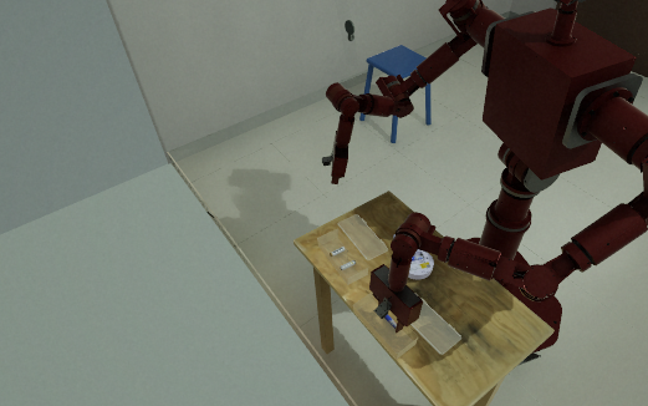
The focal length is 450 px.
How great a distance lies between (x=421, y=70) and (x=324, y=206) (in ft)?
3.92

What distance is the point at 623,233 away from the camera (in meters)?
0.87

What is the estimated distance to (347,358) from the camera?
188.3 cm

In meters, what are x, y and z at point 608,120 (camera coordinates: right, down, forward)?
(0.595, -0.173, 0.918)

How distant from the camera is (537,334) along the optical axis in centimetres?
116.6

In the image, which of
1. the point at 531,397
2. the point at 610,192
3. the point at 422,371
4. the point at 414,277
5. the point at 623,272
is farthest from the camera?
the point at 610,192

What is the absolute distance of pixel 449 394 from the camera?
42.10 inches

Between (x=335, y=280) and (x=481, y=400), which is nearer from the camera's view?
(x=335, y=280)

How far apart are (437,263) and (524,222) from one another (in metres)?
0.33

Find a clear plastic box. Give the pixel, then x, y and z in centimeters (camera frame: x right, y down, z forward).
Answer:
(338, 240), at (4.8, 12.1, 142.5)

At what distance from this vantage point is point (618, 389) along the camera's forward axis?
1727 millimetres

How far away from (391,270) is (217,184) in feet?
6.10

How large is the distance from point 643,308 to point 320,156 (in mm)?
1873

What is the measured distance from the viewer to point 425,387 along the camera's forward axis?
108.3cm

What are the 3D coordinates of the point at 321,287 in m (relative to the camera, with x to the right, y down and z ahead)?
(-0.008, 0.290, 1.549)

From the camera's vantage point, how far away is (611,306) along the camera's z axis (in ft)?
6.51

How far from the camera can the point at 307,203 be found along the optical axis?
2.55 m

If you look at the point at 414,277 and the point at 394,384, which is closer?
the point at 414,277
